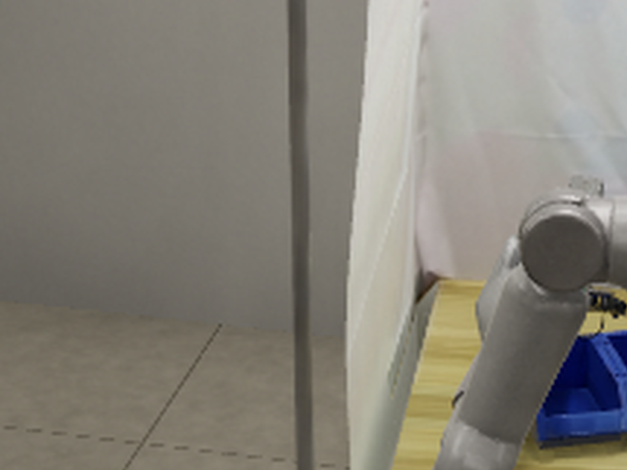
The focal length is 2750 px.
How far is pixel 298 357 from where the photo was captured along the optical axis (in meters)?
3.23

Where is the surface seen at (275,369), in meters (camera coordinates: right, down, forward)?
(-0.073, 0.258, 5.282)

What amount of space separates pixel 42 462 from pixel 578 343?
163.4 centimetres

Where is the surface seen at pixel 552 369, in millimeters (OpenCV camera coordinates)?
(272, 153, 3123)

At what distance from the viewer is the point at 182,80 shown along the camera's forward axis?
525.9 centimetres

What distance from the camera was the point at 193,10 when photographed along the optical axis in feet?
17.04

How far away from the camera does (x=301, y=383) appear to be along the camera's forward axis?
324.8 centimetres

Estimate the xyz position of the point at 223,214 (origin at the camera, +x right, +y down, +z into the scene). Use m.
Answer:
(-0.175, -0.039, 5.356)

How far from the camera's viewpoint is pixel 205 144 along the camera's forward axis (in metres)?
5.30

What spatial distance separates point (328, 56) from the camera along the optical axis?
16.925 feet

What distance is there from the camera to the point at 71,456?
16.345 ft

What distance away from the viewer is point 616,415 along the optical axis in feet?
11.33

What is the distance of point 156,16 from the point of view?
5218mm
